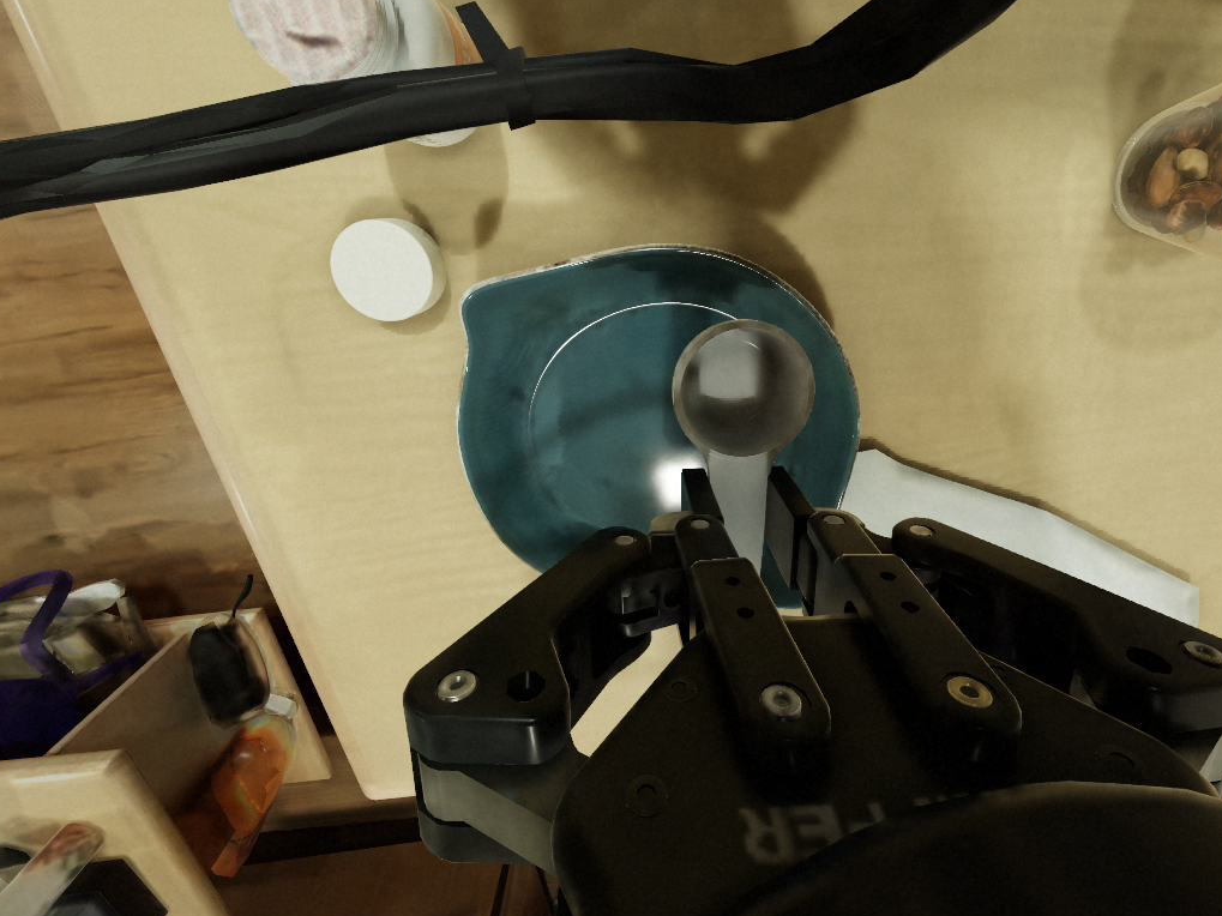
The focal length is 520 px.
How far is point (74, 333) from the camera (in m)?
1.02
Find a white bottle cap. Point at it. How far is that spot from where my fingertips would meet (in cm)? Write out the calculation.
Where the fingertips would meet: pixel (733, 499), depth ≈ 17.2 cm
White bottle cap: pixel (383, 272), depth ≈ 22.9 cm
Forward = object depth − fingertip depth = 22.9 − 17.2 = 5.7 cm
Right of the fingertips ≈ -14.4 cm
Down from the fingertips ≈ -8.6 cm
Straight-line distance = √(forward² + right² + down²) = √(5.7² + (-14.4)² + (-8.6)²) = 17.7 cm
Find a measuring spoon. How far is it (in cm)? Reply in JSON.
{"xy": [735, 383], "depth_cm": 17.1}
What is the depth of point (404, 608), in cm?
31.0
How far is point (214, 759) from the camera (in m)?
1.12
